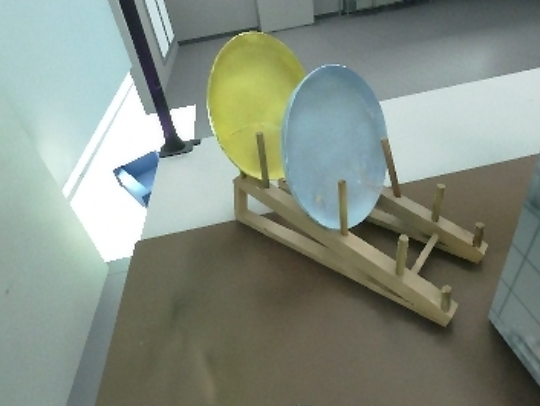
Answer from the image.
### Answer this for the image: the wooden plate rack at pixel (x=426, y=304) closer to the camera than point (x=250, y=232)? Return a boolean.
true

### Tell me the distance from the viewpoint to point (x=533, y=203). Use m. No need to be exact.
Point (x=533, y=203) sits about 0.25 meters away.

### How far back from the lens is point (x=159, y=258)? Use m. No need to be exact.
0.47 meters from the camera.

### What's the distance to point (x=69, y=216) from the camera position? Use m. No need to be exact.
The depth is 1.31 meters.

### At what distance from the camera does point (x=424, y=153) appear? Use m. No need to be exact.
Close to 0.58 meters.

